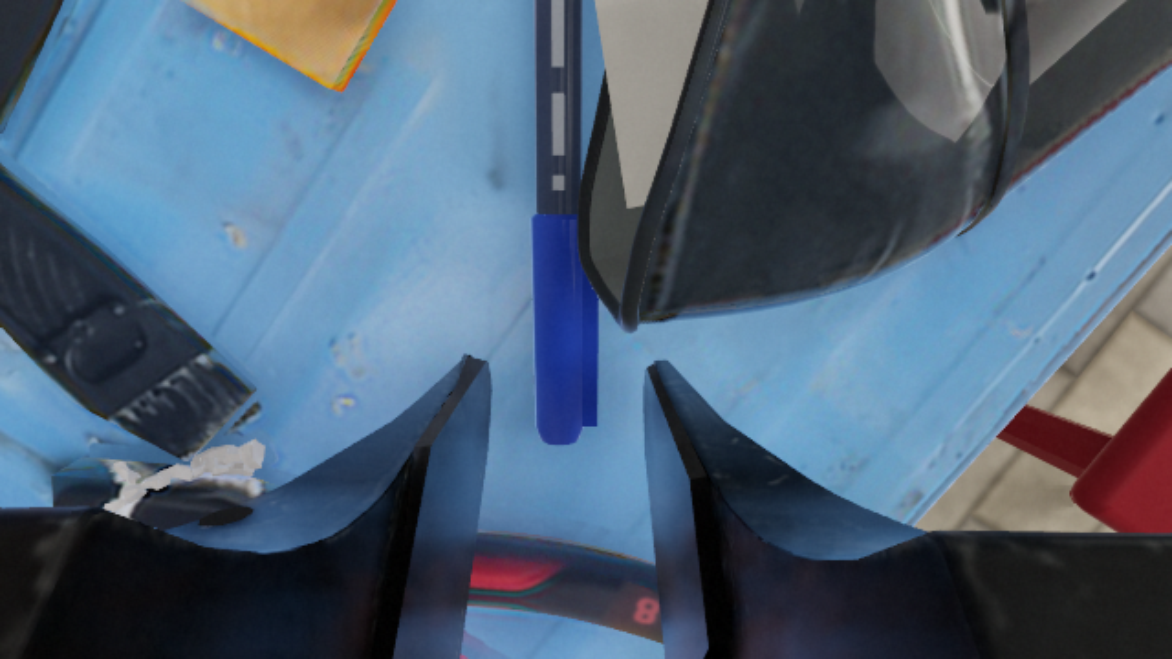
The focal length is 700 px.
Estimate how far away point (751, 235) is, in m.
0.099
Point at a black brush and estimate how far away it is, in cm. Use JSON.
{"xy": [116, 326], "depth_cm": 15.4}
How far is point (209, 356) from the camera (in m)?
0.158
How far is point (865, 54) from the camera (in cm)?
9.0
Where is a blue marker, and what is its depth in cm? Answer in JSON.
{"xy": [555, 66], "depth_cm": 14.0}
